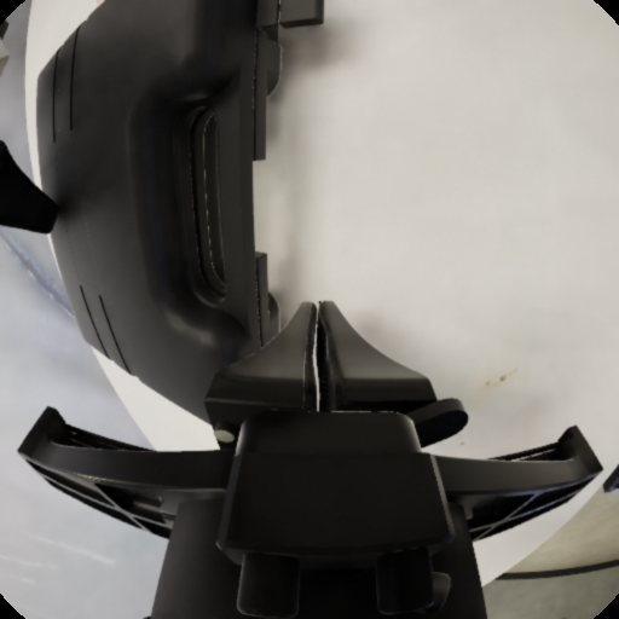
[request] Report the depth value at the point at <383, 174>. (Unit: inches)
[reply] The camera is 4.5 inches from the point at <383, 174>.
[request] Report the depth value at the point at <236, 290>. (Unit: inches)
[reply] The camera is 5.1 inches from the point at <236, 290>.
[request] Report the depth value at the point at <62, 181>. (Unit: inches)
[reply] The camera is 5.0 inches from the point at <62, 181>.
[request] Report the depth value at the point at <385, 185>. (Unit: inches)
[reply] The camera is 4.6 inches from the point at <385, 185>.
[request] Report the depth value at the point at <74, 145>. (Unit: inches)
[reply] The camera is 4.2 inches from the point at <74, 145>.
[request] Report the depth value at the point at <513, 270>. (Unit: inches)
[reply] The camera is 4.2 inches from the point at <513, 270>.
